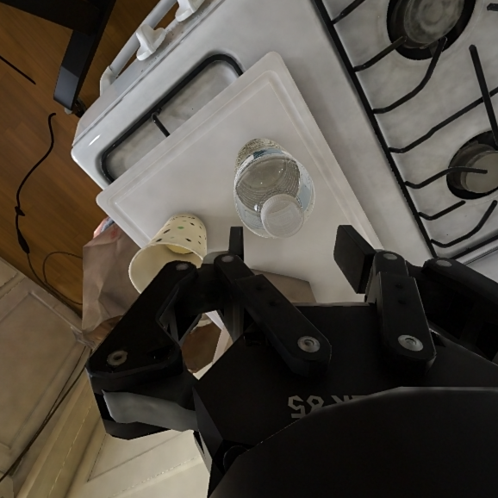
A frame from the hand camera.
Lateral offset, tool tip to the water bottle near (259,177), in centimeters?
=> left by 1.2cm
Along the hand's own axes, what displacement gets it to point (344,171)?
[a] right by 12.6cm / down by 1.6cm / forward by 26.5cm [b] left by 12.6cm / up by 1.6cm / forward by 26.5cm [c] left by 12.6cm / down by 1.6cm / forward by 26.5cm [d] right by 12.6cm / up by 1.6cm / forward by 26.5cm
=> [a] right by 12.6cm / down by 1.6cm / forward by 26.5cm
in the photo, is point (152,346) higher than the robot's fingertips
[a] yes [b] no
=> [b] no
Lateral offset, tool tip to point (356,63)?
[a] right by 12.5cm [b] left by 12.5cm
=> [a] right by 12.5cm
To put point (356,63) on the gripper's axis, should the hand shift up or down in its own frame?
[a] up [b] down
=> [a] up
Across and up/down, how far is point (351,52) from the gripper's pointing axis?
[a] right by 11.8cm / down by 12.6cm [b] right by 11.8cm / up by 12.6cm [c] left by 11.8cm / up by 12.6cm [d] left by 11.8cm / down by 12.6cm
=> [b] right by 11.8cm / up by 12.6cm
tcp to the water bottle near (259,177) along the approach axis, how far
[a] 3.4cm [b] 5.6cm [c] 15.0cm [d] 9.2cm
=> [b] 5.6cm
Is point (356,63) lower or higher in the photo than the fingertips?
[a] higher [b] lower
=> [a] higher
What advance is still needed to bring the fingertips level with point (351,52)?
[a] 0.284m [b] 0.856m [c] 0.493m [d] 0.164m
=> [a] 0.284m
